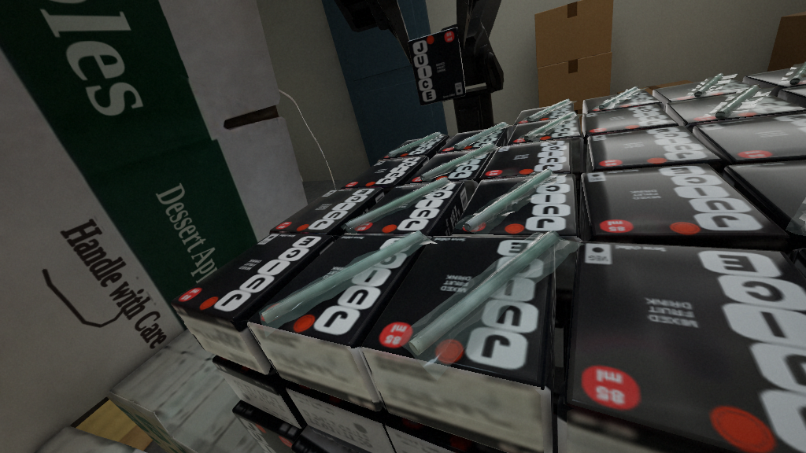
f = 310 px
How wide should I open the fingers to get around the juice carton @ x=433, y=75?
around 48 mm
